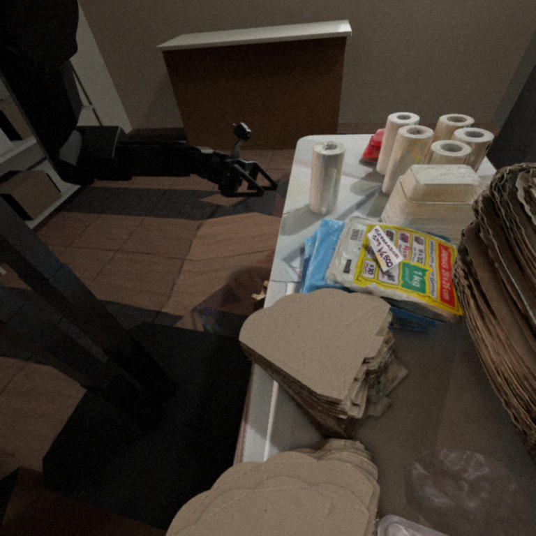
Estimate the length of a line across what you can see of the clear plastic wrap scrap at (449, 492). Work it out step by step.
Physical size ≈ 16.7 cm
Endpoints: (405, 492), (522, 492)
Size in pixels = 522 - 405 = 117 px
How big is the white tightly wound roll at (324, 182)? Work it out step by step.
Physical size ≈ 21.5 cm
Endpoints: (320, 213), (330, 140)
Size in pixels = √((330 - 320)² + (213 - 140)²) = 74 px
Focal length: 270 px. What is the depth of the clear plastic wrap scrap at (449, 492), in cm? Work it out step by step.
Depth = focal length · physical size / size in pixels = 270 · 16.7 / 117 = 38.5 cm
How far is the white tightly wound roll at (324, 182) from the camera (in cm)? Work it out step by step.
Depth = focal length · physical size / size in pixels = 270 · 21.5 / 74 = 78.4 cm
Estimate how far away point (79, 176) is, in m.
0.65
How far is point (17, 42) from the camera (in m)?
0.33
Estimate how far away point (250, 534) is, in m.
0.36
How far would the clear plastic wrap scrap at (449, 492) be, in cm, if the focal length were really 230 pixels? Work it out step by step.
Depth = focal length · physical size / size in pixels = 230 · 16.7 / 117 = 32.8 cm
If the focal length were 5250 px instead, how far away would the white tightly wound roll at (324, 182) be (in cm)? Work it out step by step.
Depth = focal length · physical size / size in pixels = 5250 · 21.5 / 74 = 1525.3 cm
